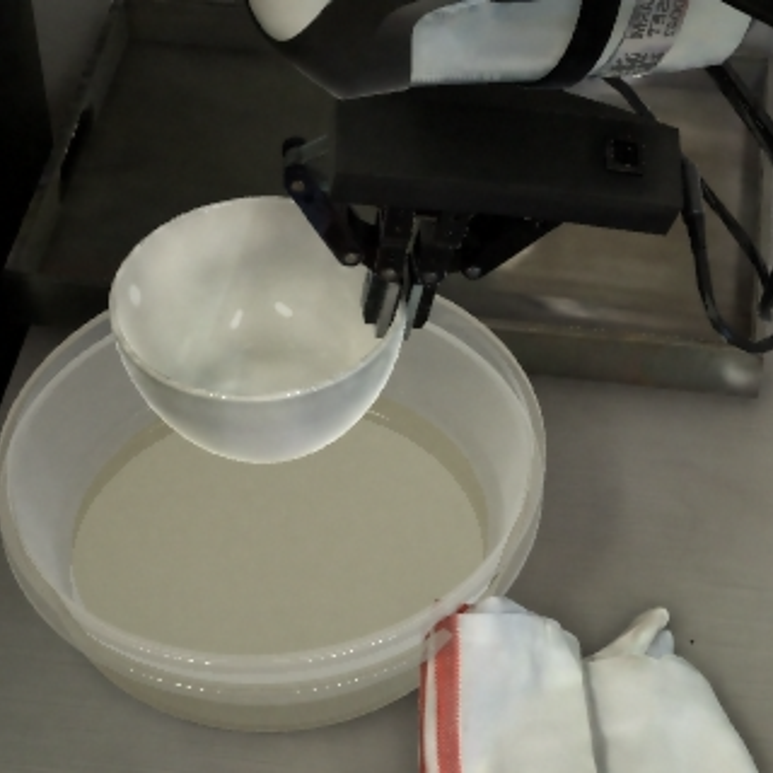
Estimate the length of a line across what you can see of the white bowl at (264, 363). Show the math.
Actual size ~ 13.2 cm
Edges: (142, 240), (359, 419)
Size in the image = sqrt((359 - 142)**2 + (419 - 240)**2) = 281 px
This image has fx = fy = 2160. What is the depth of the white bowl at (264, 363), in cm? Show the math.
Distance from the camera = focal length * actual size / size in the image = 2160 * 13.2 / 281 = 101.5 cm
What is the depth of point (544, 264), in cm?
123.1
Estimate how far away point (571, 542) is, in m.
1.094
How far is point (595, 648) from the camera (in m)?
1.048
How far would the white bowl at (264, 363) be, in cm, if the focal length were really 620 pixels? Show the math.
Distance from the camera = focal length * actual size / size in the image = 620 * 13.2 / 281 = 29.1 cm
